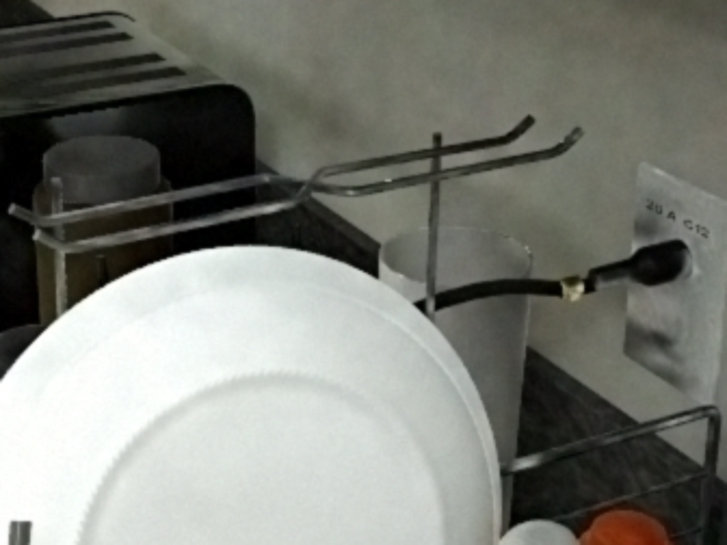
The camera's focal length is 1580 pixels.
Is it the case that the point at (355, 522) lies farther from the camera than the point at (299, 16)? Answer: No.
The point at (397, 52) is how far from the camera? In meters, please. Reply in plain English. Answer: Roughly 1.054 metres.
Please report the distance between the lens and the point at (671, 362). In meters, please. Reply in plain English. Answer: About 0.867 metres.
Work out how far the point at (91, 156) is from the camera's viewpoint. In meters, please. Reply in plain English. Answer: I'd say 1.045 metres.
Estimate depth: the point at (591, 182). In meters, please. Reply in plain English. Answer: 0.902 metres.
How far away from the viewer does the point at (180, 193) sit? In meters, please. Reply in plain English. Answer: Somewhere near 0.562 metres.
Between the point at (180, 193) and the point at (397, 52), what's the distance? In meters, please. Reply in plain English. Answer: About 0.513 metres.
